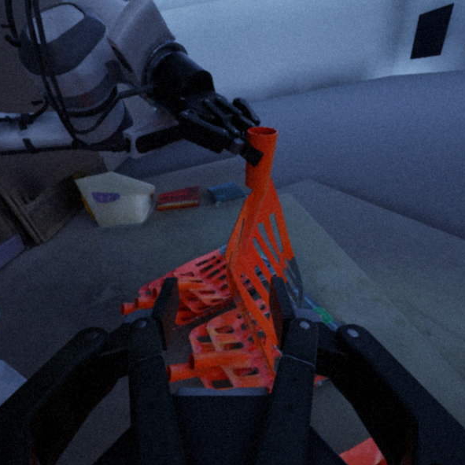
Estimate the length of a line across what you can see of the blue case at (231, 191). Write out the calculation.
Real size ~ 22.8 cm
Edges: (212, 197), (242, 189)
Size in pixels = sqrt((242 - 212)**2 + (197 - 189)**2) = 31 px
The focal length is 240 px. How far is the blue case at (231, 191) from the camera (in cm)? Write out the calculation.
Depth = focal length * real size / size in pixels = 240 * 22.8 / 31 = 176.5 cm
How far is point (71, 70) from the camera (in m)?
0.285
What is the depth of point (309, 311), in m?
0.116
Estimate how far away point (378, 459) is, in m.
0.407
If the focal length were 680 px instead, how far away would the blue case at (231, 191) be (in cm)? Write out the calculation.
Depth = focal length * real size / size in pixels = 680 * 22.8 / 31 = 500.1 cm
